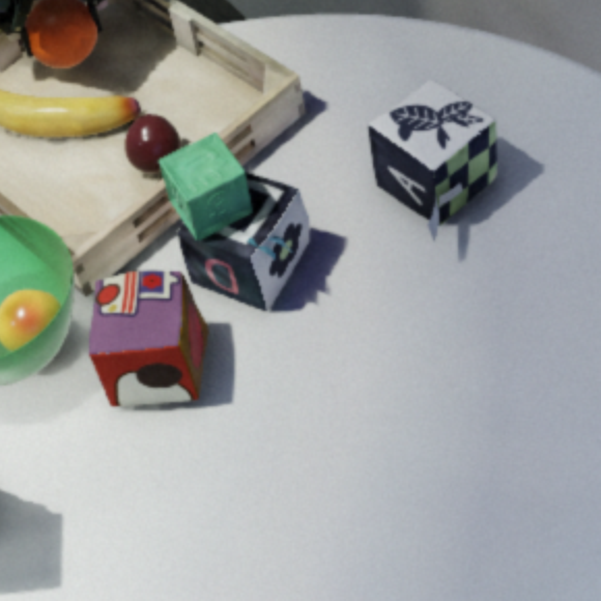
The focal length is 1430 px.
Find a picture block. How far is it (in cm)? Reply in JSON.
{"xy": [127, 322], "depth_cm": 113.2}
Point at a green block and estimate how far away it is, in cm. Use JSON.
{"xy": [206, 208], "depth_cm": 115.8}
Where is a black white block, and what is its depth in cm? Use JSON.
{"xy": [255, 239], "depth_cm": 116.7}
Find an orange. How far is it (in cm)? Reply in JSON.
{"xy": [50, 23], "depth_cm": 138.3}
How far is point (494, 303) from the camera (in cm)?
117.7
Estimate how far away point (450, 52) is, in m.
1.366
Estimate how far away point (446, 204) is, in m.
1.221
